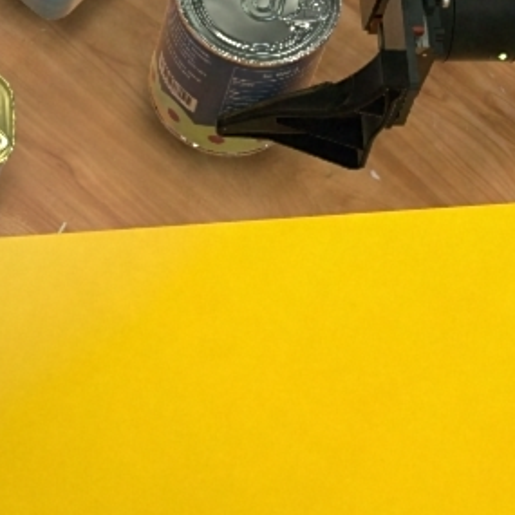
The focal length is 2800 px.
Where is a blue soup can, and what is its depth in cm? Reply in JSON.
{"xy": [275, 13], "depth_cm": 141.5}
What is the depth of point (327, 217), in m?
1.12
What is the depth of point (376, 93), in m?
1.38
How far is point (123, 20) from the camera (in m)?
1.53
